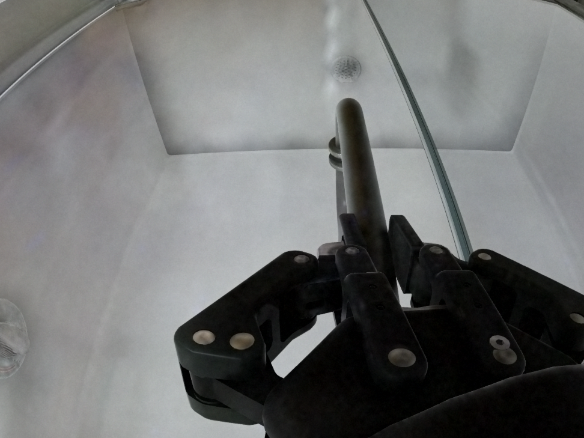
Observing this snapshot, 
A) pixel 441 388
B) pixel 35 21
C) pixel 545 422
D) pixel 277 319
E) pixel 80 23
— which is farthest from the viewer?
pixel 80 23

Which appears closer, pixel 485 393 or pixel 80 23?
pixel 485 393

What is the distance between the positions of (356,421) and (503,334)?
42mm

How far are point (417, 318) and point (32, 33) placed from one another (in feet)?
3.208

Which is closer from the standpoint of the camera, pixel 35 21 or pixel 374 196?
pixel 374 196

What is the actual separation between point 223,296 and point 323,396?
0.043 meters

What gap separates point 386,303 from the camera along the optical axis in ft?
0.294

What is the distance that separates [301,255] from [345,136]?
0.121 m

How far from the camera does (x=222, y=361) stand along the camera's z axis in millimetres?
79

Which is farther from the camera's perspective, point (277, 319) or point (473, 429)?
point (277, 319)

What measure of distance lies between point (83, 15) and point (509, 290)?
1.166m

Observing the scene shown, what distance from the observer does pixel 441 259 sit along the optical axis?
11.8 centimetres

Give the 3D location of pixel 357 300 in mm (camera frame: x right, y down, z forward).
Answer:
(17, 21, 92)

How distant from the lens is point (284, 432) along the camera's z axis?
6.3 cm

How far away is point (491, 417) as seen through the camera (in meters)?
0.034

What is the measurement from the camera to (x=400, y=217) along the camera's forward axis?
16.3cm

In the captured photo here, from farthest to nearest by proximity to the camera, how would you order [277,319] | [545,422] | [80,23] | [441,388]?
[80,23], [277,319], [441,388], [545,422]

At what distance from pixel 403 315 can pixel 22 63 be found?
928mm

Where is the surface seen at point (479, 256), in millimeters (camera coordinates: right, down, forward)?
(69, 14, 120)

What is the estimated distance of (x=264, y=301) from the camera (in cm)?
10.0

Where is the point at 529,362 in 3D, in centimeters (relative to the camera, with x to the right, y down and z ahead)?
(5.9, 3.6, 7.2)

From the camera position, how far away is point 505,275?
109 millimetres

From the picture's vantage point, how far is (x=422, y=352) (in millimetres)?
72
